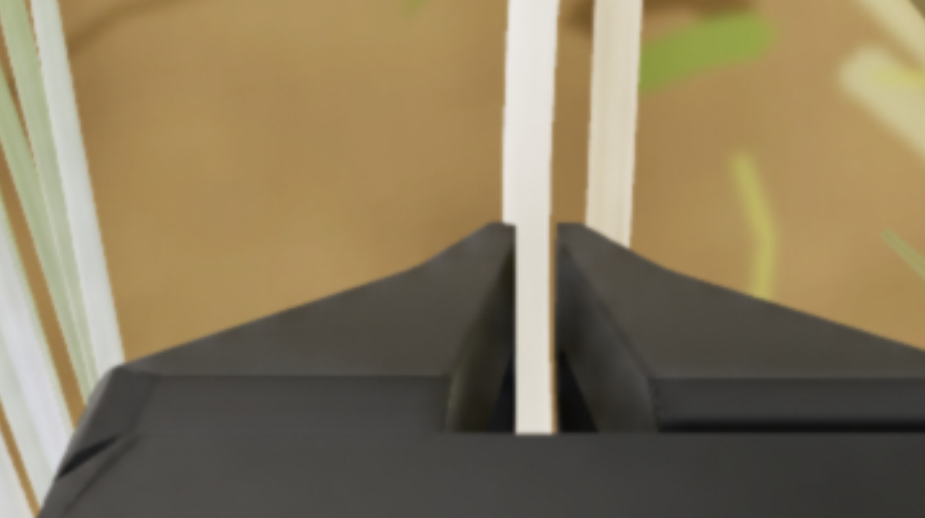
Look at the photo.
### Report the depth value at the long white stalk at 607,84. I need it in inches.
6.3

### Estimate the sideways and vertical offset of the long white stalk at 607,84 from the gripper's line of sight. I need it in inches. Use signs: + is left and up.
[-0.3, 0.7]

